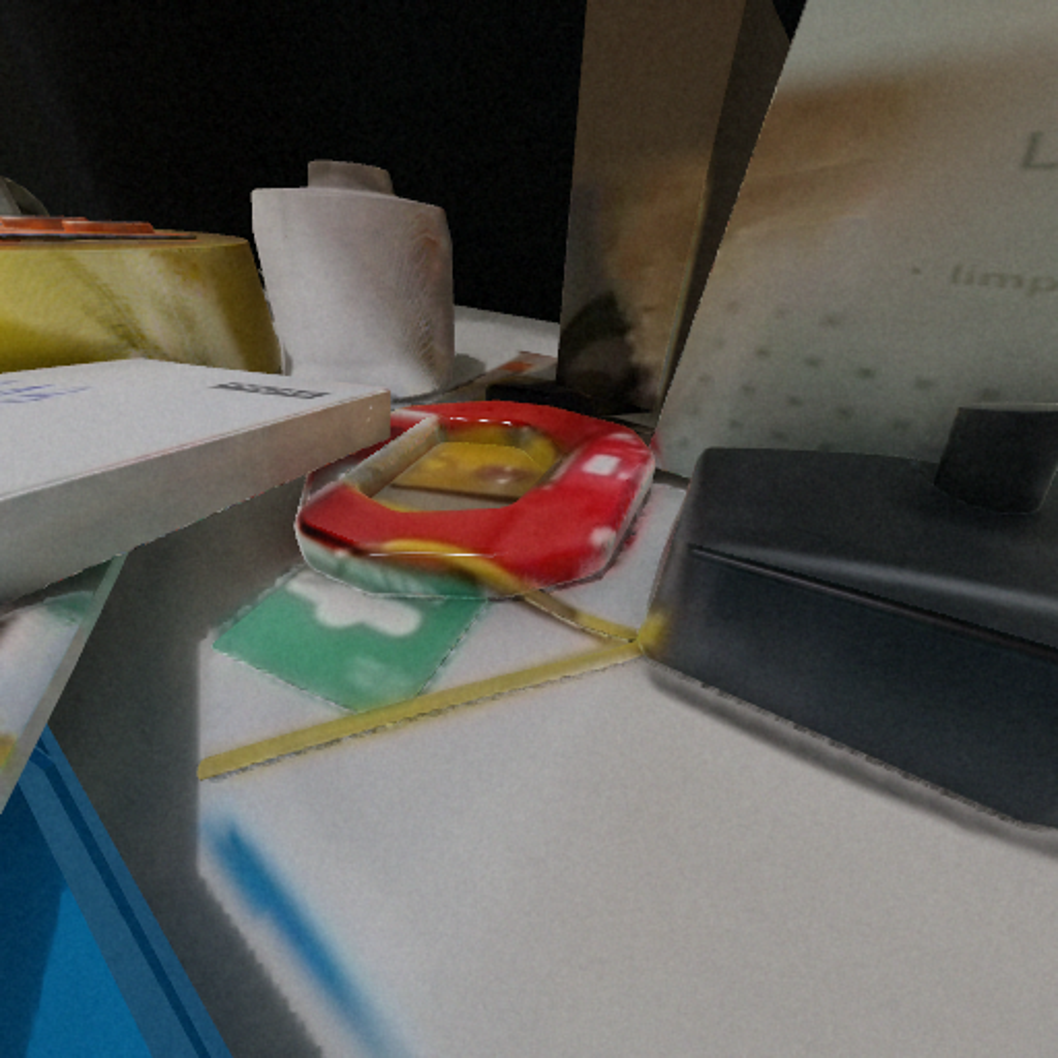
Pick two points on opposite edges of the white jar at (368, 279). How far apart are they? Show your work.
Real size ≈ 5.4 cm
Edges: (266, 283), (452, 277)
Size in pixels = √((452 - 266)² + (283 - 277)²) = 186 px
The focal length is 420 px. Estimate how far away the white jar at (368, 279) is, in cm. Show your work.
Depth = focal length × real size / size in pixels = 420 × 5.4 / 186 = 12.2 cm
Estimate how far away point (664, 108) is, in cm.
8.9
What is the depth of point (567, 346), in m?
0.127
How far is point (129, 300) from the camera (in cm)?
10.6
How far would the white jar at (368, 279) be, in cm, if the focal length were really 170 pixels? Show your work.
Depth = focal length × real size / size in pixels = 170 × 5.4 / 186 = 4.9 cm
